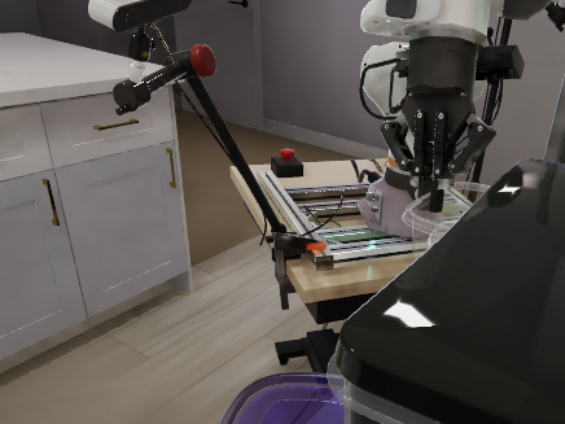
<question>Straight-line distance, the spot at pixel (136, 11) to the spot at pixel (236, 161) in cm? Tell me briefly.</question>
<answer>Straight line: 37.7 cm.</answer>
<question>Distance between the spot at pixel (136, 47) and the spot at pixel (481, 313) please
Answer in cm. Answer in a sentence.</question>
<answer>That's roughly 67.3 cm.</answer>
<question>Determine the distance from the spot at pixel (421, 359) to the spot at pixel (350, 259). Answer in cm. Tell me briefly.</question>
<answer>Roughly 100.2 cm in a straight line.</answer>
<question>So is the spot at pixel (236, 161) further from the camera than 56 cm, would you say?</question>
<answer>yes</answer>
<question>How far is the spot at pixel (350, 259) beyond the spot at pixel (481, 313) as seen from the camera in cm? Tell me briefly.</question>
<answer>Around 96.8 cm, I think.</answer>
